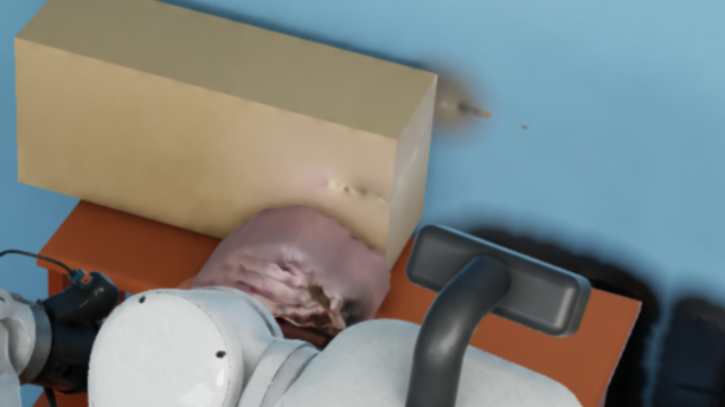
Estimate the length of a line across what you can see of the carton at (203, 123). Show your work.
Physical span ≈ 43.2 cm
Edge pixels: (15, 74), (426, 181)
Span in pixels = √((426 − 15)² + (181 − 74)²) = 425 px
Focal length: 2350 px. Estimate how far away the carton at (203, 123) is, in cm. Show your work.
Depth = focal length × physical span / span in pixels = 2350 × 43.2 / 425 = 238.9 cm
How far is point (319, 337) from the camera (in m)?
2.330
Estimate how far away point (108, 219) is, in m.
2.440
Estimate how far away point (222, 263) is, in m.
2.319
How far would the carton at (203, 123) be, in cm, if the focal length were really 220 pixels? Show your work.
Depth = focal length × physical span / span in pixels = 220 × 43.2 / 425 = 22.4 cm
